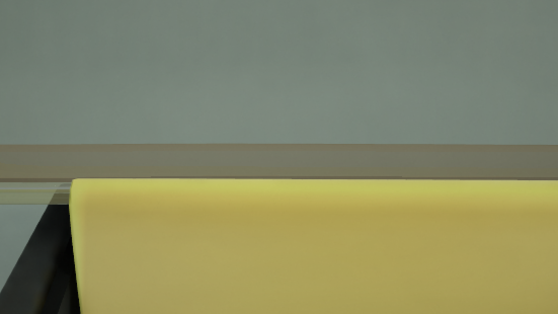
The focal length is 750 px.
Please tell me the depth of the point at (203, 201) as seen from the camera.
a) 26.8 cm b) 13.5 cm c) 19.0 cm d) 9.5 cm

d

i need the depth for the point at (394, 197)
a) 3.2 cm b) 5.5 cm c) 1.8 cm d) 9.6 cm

d

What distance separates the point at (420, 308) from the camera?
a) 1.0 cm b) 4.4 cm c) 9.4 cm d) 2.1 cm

c

